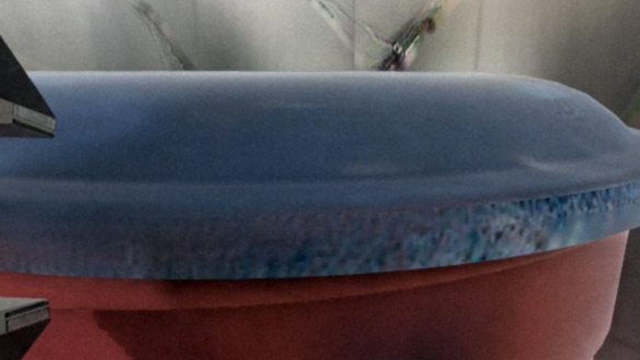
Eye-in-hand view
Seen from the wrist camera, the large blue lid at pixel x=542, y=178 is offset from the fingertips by 172 millimetres to the right.
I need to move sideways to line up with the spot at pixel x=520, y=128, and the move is 174 millimetres to the right.
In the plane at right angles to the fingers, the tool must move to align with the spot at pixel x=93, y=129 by 0 millimetres to the right and 34 millimetres up.
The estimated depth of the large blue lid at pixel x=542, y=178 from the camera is 214 millimetres.
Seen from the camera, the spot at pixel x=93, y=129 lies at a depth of 213 millimetres.
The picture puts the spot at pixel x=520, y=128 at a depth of 242 millimetres.
